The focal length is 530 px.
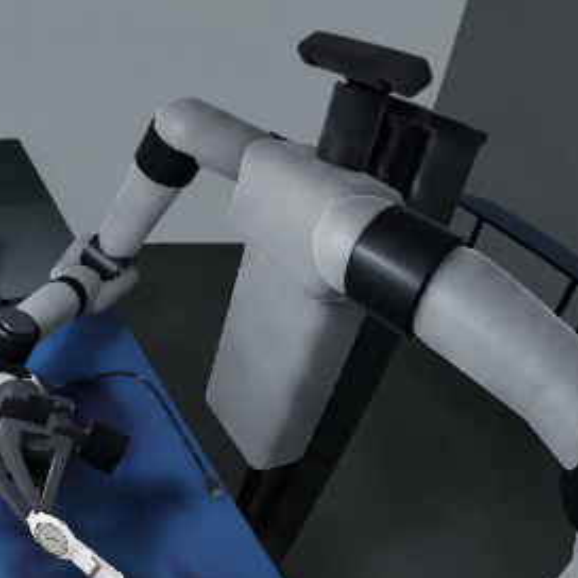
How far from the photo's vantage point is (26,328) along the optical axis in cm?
51.9

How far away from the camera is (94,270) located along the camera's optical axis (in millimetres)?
743

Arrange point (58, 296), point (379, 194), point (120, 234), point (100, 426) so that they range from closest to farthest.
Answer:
point (100, 426) → point (379, 194) → point (58, 296) → point (120, 234)

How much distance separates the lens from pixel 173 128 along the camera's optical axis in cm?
61.7

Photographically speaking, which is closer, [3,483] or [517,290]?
[517,290]

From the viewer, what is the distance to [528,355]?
0.316 metres

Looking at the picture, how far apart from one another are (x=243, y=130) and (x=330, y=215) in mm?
303

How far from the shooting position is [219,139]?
2.097ft

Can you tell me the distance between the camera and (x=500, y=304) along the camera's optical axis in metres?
0.333

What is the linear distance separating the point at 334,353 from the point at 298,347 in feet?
0.174

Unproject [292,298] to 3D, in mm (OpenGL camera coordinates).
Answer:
(4, -11, -605)

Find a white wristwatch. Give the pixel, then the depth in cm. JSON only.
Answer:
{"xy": [66, 542], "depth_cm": 33.6}

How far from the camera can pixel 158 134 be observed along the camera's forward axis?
632 mm

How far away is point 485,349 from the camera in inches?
13.12

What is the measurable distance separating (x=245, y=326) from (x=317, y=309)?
0.452 feet

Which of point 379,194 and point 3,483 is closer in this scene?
point 3,483

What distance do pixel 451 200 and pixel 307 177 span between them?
0.233 m

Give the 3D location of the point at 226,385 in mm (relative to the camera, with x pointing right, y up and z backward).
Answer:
(-87, -136, -729)
